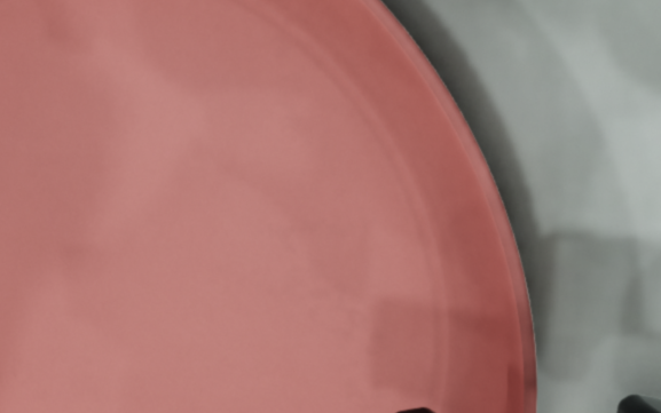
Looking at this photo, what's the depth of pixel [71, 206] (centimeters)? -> around 17.1 cm
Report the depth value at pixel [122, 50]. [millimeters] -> around 154 mm
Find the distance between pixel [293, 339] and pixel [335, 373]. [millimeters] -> around 12 mm
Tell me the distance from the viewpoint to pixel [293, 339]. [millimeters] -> around 157 mm
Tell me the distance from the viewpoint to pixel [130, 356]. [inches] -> around 6.9 in
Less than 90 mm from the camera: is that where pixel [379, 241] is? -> no
